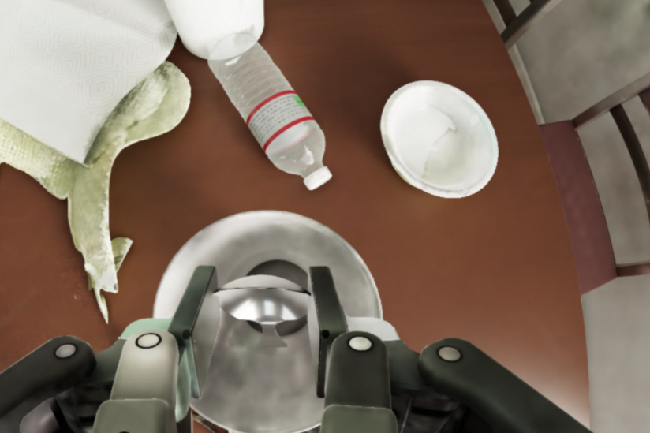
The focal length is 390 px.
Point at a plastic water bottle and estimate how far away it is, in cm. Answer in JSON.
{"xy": [290, 116], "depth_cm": 37.5}
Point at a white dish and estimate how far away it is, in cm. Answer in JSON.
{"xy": [457, 130], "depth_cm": 40.9}
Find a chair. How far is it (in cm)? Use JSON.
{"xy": [536, 10], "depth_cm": 54.7}
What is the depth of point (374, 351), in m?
0.074
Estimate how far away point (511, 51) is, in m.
1.121
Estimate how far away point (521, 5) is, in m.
1.001
